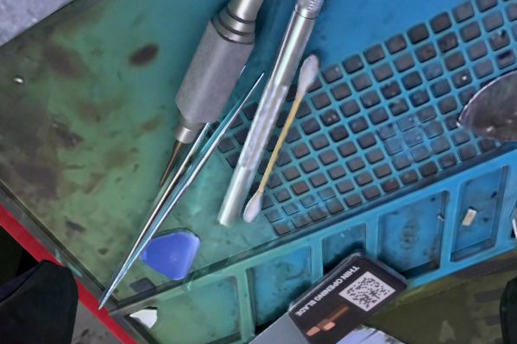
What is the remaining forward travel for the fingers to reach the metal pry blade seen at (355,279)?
Roughly 9.1 cm.
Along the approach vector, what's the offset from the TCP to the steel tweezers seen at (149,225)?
Roughly 9.2 cm.
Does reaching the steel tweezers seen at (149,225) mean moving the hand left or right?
Left.
